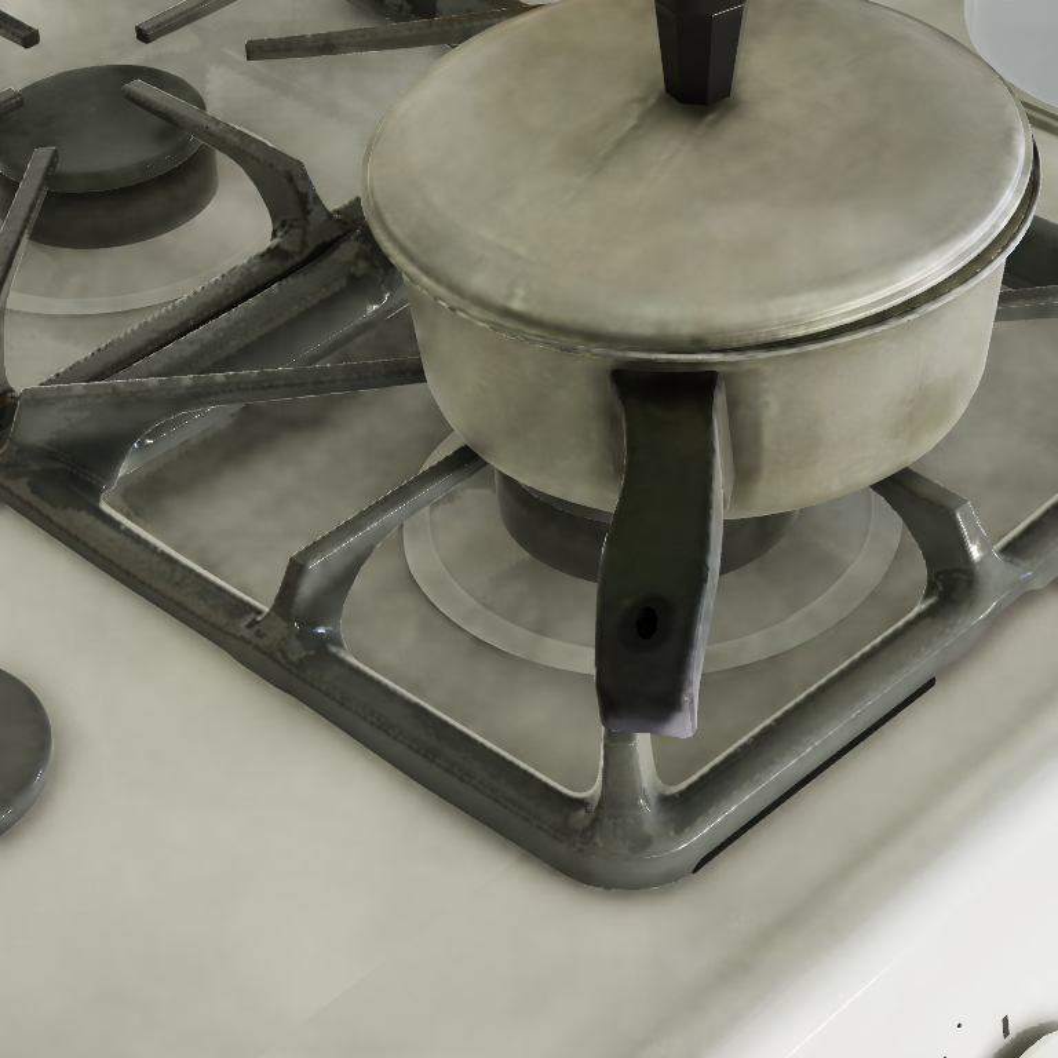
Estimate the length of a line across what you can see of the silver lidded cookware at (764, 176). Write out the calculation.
Actual size ~ 15.7 cm
Opposite edges: (359, 176), (1029, 176)
Apparent size = 1029 - 359 = 670 px
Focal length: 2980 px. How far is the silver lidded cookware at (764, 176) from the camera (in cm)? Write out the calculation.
Depth = focal length * actual size / apparent size = 2980 * 15.7 / 670 = 69.8 cm
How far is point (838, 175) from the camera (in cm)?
67.9
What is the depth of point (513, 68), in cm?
72.4
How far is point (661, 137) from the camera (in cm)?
69.1
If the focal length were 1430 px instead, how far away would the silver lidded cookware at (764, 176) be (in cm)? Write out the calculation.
Depth = focal length * actual size / apparent size = 1430 * 15.7 / 670 = 33.5 cm
